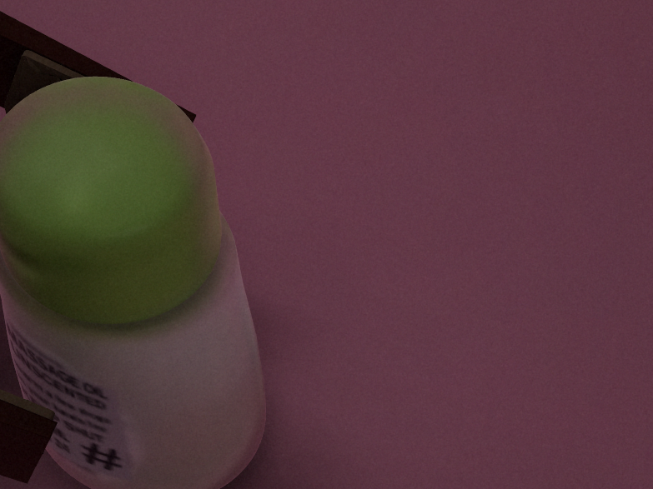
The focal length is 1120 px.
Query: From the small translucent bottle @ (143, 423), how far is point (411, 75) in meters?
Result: A string stretched from the small translucent bottle @ (143, 423) to point (411, 75) would measure 0.170 m.
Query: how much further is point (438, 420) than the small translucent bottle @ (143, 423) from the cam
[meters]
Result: Compared with the small translucent bottle @ (143, 423), point (438, 420) is farther from the lens by 0.047 m.
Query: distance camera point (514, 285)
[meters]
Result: Looking through the camera, point (514, 285) is about 0.305 m away.
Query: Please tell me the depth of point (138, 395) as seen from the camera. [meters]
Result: In camera coordinates, point (138, 395) has a depth of 0.223 m.
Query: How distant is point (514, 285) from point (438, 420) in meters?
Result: The direct distance between point (438, 420) and point (514, 285) works out to 0.048 m.
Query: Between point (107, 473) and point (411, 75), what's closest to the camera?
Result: Measured from the camera, the closer of point (107, 473) and point (411, 75) is point (107, 473).
